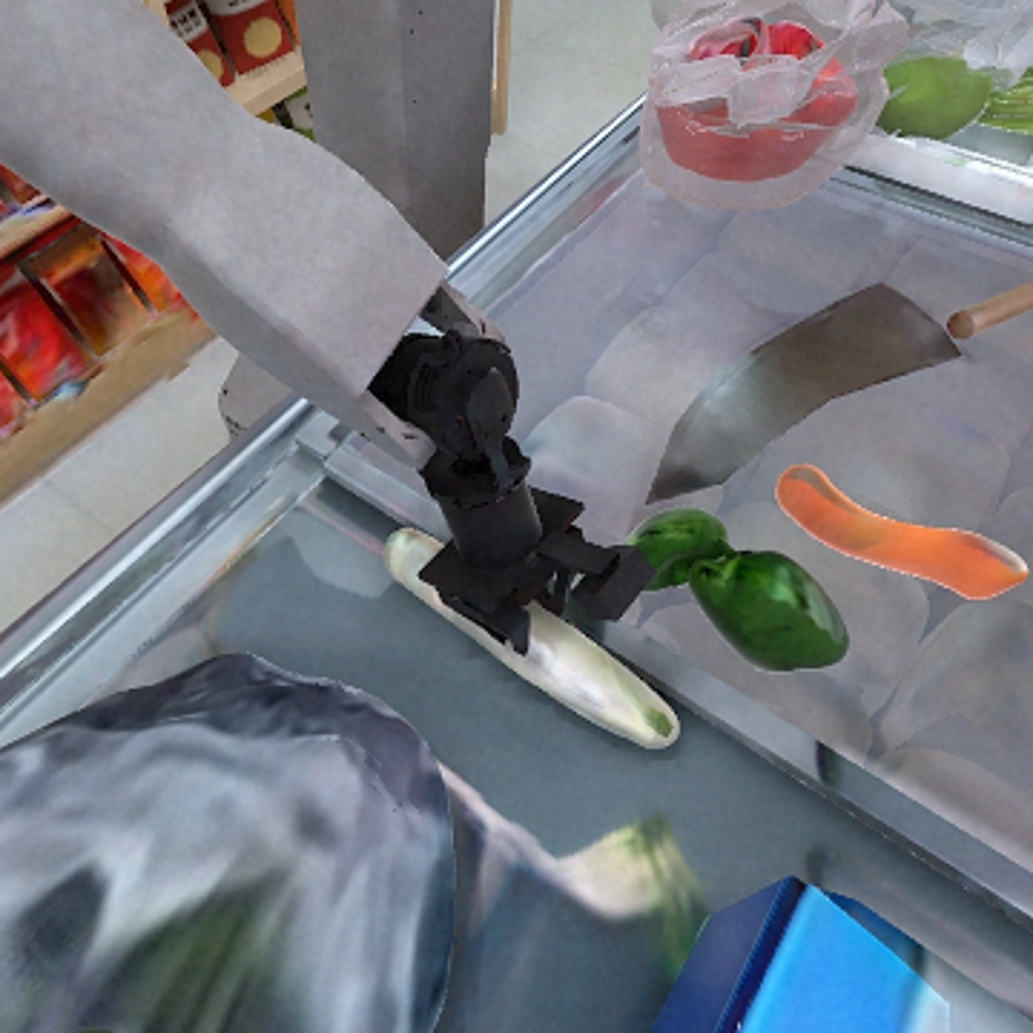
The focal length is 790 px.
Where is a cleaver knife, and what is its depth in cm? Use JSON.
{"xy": [730, 400], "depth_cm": 73.7}
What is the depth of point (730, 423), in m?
0.721
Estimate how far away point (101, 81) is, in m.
0.348
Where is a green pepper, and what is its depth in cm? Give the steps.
Pixel: (730, 592)
Edge pixels: (719, 559), (827, 668)
Apparent span = √((827 − 719)² + (668 − 559)²) = 153 px
Actual span ≈ 9.8 cm
Distance = focal length × actual span ÷ apparent span = 790 × 9.8 ÷ 153 = 50.6 cm
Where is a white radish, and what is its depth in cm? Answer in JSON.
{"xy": [572, 678], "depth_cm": 55.0}
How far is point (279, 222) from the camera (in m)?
0.378
